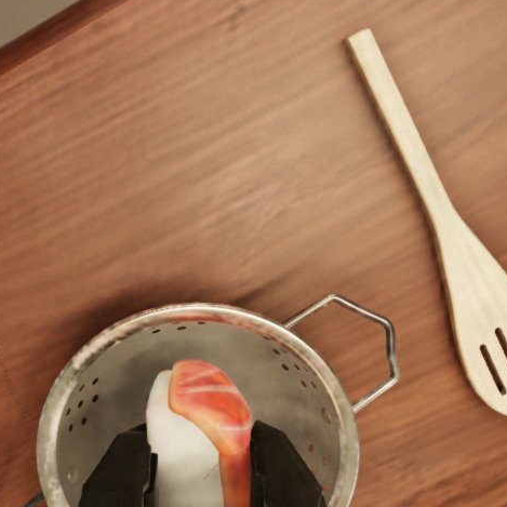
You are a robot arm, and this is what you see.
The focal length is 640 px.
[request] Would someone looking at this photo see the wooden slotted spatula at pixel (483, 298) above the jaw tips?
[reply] Yes.
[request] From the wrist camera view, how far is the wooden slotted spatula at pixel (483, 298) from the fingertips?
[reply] Roughly 11.0 centimeters.
